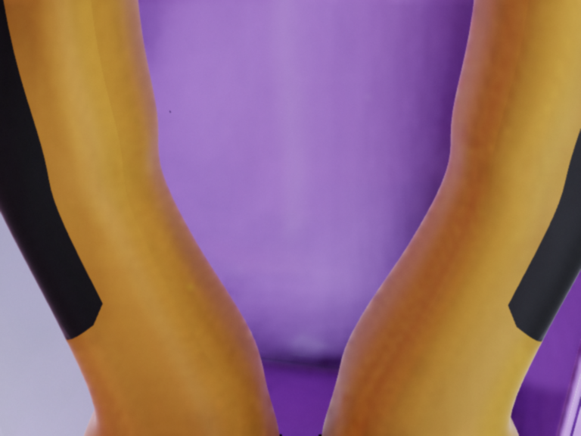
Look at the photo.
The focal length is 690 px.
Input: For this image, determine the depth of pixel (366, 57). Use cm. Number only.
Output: 20.0
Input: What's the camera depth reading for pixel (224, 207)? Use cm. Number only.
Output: 22.7
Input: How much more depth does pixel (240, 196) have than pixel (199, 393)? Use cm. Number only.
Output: 16.1
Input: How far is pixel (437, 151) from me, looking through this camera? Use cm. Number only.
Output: 20.7
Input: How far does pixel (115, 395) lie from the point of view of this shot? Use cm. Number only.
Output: 6.4
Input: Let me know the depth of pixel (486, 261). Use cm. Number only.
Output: 6.1
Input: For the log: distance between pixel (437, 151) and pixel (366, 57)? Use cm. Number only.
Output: 3.5
